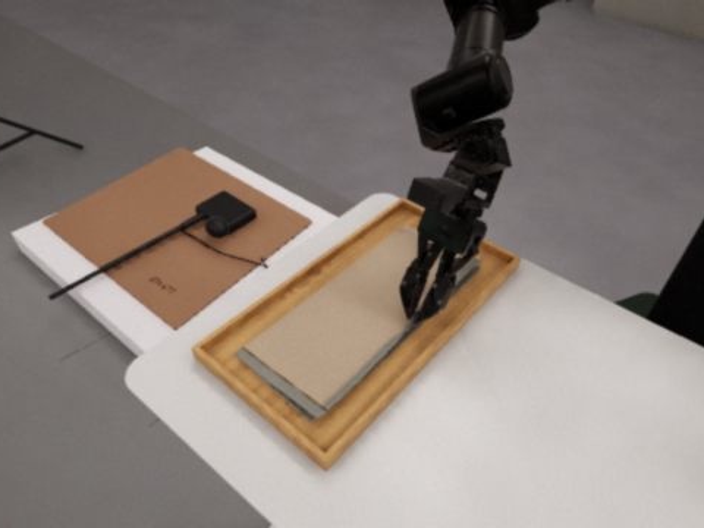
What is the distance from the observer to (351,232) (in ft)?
3.250

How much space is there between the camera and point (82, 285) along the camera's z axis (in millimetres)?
1839

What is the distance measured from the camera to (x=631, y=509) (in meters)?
0.617

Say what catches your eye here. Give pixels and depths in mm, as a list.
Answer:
- brown board [189,273]: 1870 mm
- black equipment [236,214]: 2026 mm
- wooden tray [387,395]: 704 mm
- white box [121,319]: 1733 mm

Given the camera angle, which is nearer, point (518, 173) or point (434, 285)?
point (434, 285)

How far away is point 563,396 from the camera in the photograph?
731 millimetres

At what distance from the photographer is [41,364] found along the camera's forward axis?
1.722m

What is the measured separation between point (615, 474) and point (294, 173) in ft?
6.766

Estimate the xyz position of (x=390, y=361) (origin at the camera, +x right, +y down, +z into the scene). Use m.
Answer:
(0.057, 0.141, 0.765)

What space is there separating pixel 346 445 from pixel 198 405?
8.24 inches

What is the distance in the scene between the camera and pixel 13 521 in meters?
1.378

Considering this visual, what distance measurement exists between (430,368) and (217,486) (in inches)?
36.68

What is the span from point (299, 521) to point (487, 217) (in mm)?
1855

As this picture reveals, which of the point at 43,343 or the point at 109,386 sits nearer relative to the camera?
the point at 109,386

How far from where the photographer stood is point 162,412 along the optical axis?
71.3 cm

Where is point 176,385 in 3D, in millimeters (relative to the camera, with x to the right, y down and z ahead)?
(-240, 167, 745)

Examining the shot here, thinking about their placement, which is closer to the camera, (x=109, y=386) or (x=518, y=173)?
(x=109, y=386)

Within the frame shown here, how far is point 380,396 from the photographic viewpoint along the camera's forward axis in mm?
702
